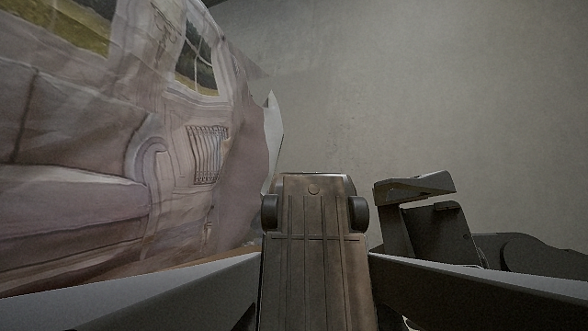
<question>how far away is the surface at x=566, y=156 from the camera in this shot
Give it in centimetres. Return JSON.</question>
<answer>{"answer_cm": 61.4}</answer>
<question>Estimate how far from the lens the surface at x=509, y=108 is. Give it in centimetres. Return JSON.</question>
<answer>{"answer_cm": 69.1}</answer>
<question>Measure the straight-line distance from the surface at x=415, y=40 to the surface at x=580, y=202. Give it in centimetres. Return JSON.</question>
<answer>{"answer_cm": 75.2}</answer>
<question>How far is the surface at x=364, y=27 away from the surface at x=560, y=84? Give it in centimetres. Return JSON.</question>
<answer>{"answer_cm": 72.4}</answer>
<question>More than 200 centimetres between the camera and the surface at x=364, y=27? Return JSON.</question>
<answer>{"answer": false}</answer>
